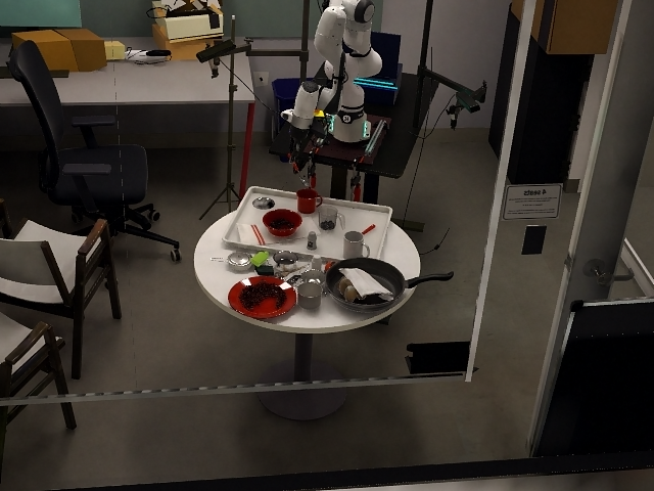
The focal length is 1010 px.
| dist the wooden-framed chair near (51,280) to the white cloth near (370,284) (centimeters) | 138 |
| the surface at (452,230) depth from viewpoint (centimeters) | 561 |
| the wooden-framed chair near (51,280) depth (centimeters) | 421 |
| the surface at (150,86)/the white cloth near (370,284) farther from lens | surface at (150,86) |
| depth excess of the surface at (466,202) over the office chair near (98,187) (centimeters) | 96 |
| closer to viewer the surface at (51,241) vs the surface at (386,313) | surface at (386,313) |
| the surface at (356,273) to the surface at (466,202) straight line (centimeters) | 221 |
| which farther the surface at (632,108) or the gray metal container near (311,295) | gray metal container near (311,295) |
